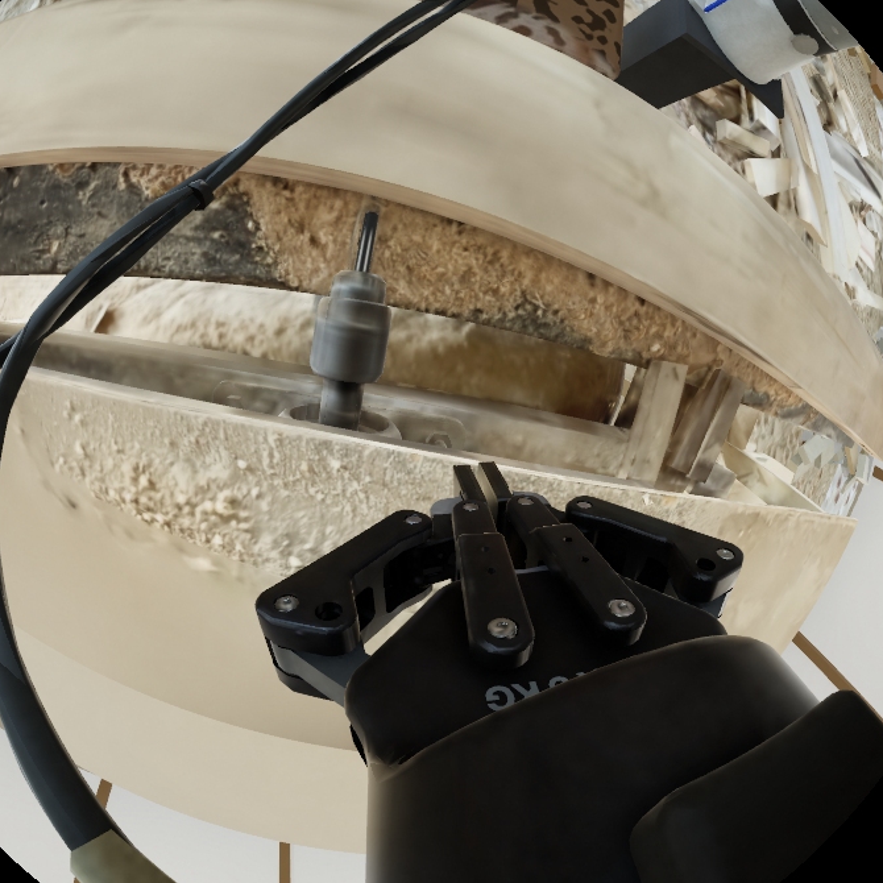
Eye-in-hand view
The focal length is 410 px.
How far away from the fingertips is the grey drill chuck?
14.7 cm
